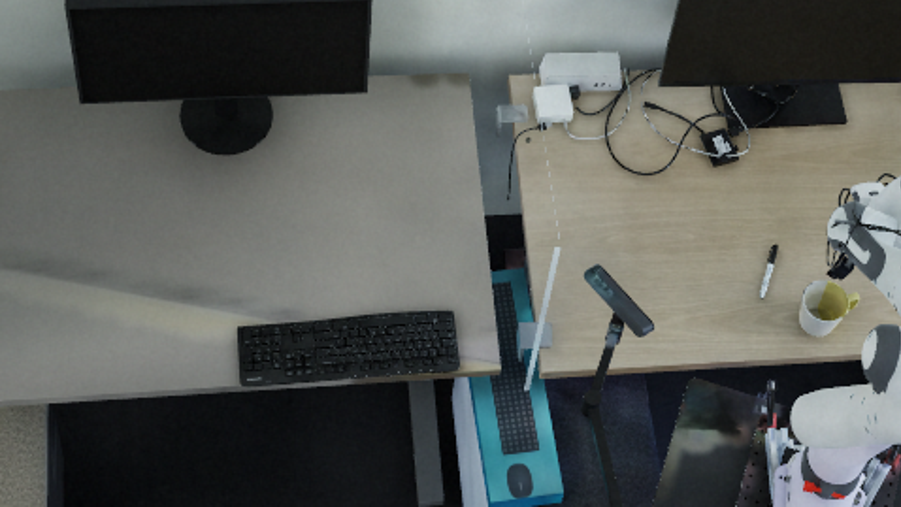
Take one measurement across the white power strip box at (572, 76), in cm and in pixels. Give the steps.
Actual size ~ 17.9 cm
Edge pixels: (541, 76), (620, 76)
Size in pixels = 620 - 541 = 79 px
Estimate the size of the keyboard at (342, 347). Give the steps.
Actual size ~ 44.0 cm
Edge pixels: (239, 356), (456, 338)
Size in pixels = sqrt((456 - 239)**2 + (356 - 338)**2) = 218 px
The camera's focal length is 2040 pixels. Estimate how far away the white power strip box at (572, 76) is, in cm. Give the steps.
Depth = focal length * actual size / size in pixels = 2040 * 17.9 / 79 = 462.2 cm
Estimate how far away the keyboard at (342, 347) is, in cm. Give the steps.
Depth = focal length * actual size / size in pixels = 2040 * 44.0 / 218 = 411.7 cm
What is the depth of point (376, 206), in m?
4.371
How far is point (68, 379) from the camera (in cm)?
406.1
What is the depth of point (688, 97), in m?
4.655
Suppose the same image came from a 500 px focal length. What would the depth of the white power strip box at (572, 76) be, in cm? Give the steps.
Depth = focal length * actual size / size in pixels = 500 * 17.9 / 79 = 113.3 cm
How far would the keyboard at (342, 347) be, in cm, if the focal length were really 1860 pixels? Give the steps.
Depth = focal length * actual size / size in pixels = 1860 * 44.0 / 218 = 375.4 cm
